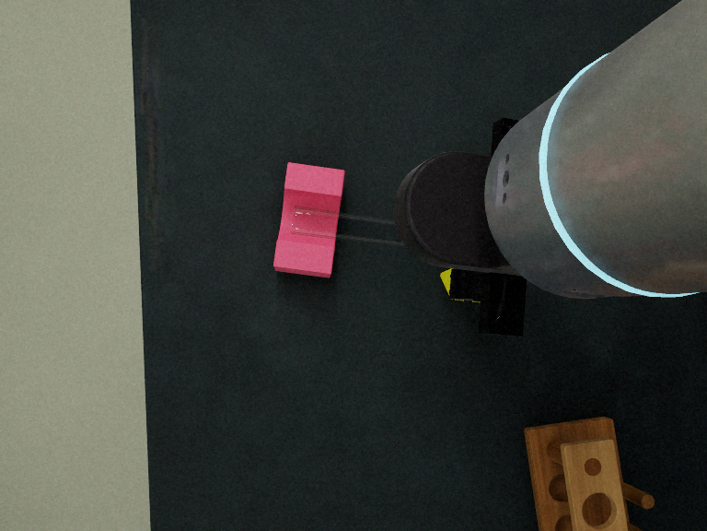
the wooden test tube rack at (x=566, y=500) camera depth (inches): 21.7
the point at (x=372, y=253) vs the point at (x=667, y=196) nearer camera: point at (x=667, y=196)
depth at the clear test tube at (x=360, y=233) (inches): 21.1
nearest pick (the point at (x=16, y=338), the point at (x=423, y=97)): point at (x=423, y=97)
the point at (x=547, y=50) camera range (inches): 23.4
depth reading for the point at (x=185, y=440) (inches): 21.6
